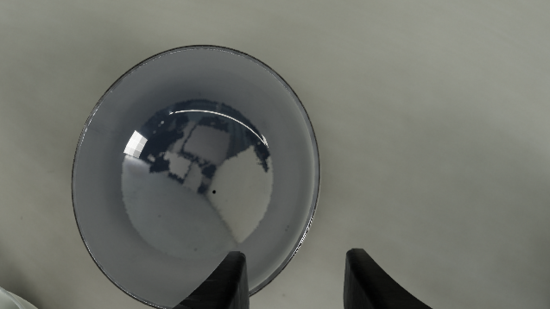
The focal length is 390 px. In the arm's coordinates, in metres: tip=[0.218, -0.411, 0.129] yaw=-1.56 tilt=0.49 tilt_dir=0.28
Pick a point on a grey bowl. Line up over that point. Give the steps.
Grey bowl: at (228, 174)
Going straight down, the gripper lands at: (320, 252)
Gap right in the image ≈ -0.057 m
Gap up in the image ≈ 0.050 m
Image right, in the arm's axes = (cos(yaw), sin(yaw)) = (cos(-1.56), sin(-1.56)) = (0.011, -1.000)
Image up, in the arm's axes = (-sin(yaw), cos(yaw)) = (1.000, 0.011)
Move = gap right × image right + gap up × image up = -0.057 × (0.011, -1.000) + 0.050 × (1.000, 0.011) = (0.049, 0.058) m
New position = tip + move = (0.218, -0.411) + (0.049, 0.058) = (0.267, -0.353) m
Length of the move = √(0.049² + 0.058²) = 0.076 m
Lined up already (within 0.02 m)? 0.076 ≥ 0.02, so no
